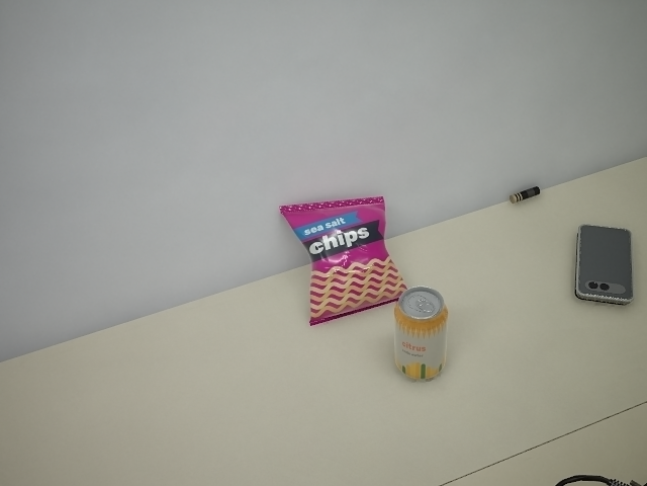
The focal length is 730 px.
Checking: how far is the grey phone located at column 601, row 256 from my camera right now?
Options: 2172 millimetres | 1036 millimetres
1036 millimetres
Estimate depth: pixel column 642, row 150.
Options: 5799 millimetres | 2665 millimetres | 12619 millimetres | 1225 millimetres
1225 millimetres
how about pixel column 319, row 399, is it farther than 1500 millimetres from the camera
Options: No | Yes
No
